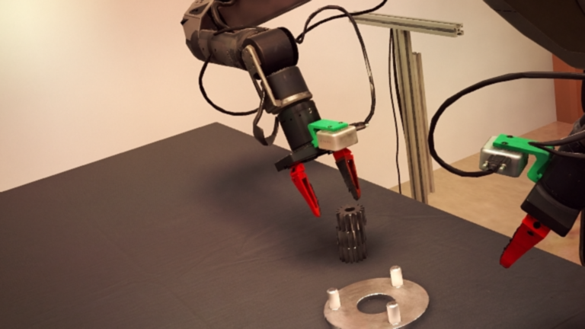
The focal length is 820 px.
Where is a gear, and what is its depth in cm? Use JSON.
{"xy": [358, 235], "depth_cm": 119.2}
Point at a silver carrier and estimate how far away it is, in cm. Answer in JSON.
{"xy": [401, 296], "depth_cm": 107.4}
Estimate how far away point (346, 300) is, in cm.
109.0
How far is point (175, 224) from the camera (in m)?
1.465
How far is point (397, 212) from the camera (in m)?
1.346
